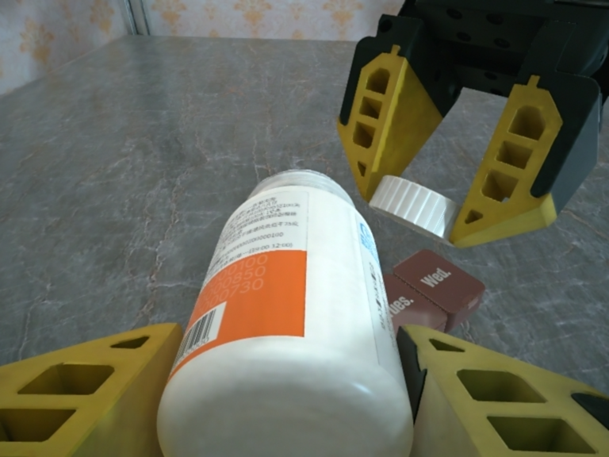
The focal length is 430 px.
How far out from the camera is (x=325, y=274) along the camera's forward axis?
0.080 metres

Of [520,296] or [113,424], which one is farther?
[520,296]

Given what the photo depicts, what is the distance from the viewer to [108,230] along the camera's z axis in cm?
29.0

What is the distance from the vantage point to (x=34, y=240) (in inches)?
11.20

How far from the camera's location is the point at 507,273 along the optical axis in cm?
24.6

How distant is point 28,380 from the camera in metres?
0.066

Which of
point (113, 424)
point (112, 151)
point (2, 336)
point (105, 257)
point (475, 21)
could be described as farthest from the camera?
point (112, 151)

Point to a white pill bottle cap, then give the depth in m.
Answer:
(404, 209), 0.171 m

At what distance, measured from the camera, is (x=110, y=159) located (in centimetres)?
36.8

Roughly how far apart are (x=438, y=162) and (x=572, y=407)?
0.302m

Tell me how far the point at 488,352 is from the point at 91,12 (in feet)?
2.411

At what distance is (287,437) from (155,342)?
3.1 centimetres

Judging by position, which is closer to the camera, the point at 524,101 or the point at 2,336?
the point at 524,101

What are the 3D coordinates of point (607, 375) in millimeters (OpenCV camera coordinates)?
(136, 66, 194)

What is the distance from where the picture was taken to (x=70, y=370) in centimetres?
7.3

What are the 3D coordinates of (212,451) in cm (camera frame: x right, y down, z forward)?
(-1.5, 3.7, 7.1)

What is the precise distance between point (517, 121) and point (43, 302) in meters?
0.251

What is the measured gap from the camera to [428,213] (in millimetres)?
169
